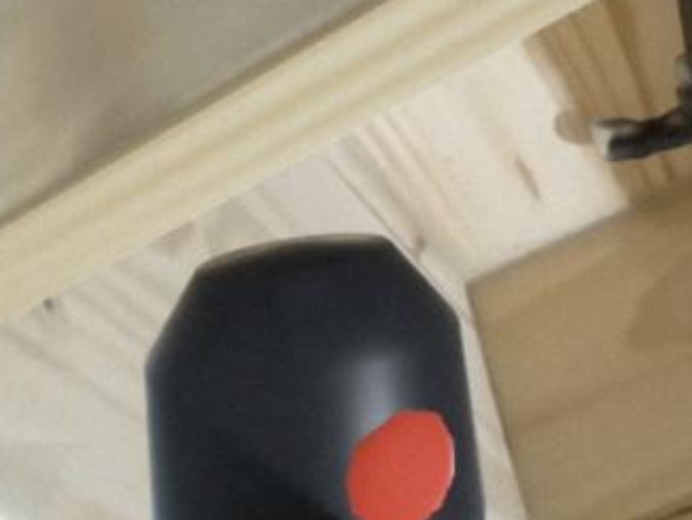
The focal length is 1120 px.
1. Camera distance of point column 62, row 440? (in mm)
About 269 mm.
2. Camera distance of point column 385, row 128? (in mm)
About 597 mm.
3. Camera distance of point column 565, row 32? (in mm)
About 566 mm.
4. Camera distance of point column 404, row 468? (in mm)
About 85 mm.
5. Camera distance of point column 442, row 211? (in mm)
About 652 mm.
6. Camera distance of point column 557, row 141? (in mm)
About 622 mm.
